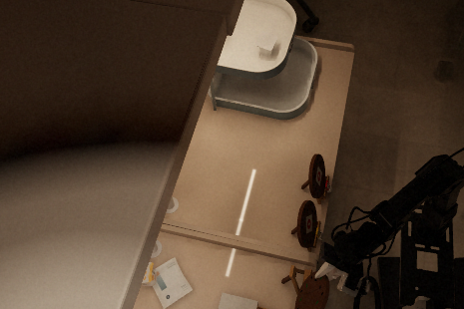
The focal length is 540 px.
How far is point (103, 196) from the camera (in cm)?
65.9
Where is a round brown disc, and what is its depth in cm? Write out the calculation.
Position in the image: (308, 225)
Opposite edges: (307, 200), (307, 247)
Size in pixels = 247 - 200 = 47 px
True size ~ 13.7 cm
Distance from the camera = focal length * true size / size in pixels = 540 * 13.7 / 47 = 157.4 cm
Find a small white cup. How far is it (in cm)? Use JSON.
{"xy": [267, 43], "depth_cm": 175.9}
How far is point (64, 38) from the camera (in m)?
0.809
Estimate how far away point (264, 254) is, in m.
1.628
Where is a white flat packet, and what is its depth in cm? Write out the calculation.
Position in the image: (166, 289)
Opposite edges: (159, 266), (178, 299)
Size in pixels = sqrt((178 - 159)**2 + (299 - 266)**2) = 38 px
True size ~ 11.8 cm
Distance from the camera = focal length * true size / size in pixels = 540 * 11.8 / 38 = 167.7 cm
